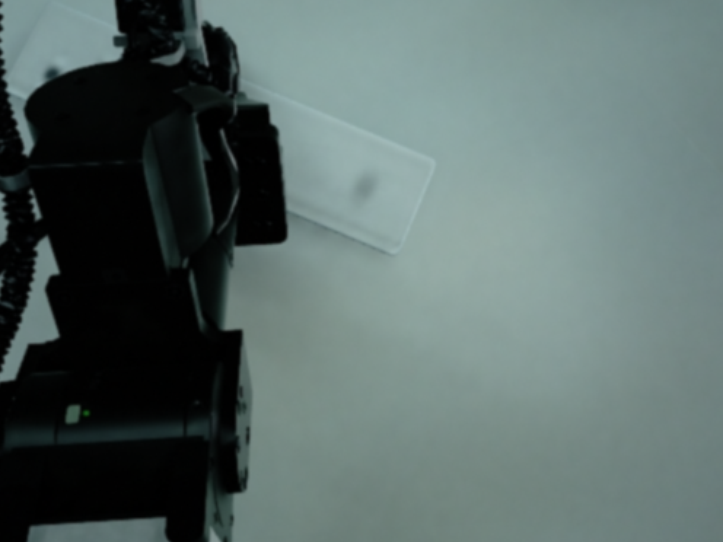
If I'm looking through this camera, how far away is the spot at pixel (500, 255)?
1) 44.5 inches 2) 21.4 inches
2
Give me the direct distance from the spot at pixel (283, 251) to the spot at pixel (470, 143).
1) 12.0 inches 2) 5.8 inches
2
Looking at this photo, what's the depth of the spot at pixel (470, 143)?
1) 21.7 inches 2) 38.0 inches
1
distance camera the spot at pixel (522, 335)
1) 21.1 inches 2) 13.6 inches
1
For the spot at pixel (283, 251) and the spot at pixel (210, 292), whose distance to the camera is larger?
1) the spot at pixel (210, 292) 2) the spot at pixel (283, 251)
2
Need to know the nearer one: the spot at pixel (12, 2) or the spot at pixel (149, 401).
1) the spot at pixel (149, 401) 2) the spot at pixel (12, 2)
1
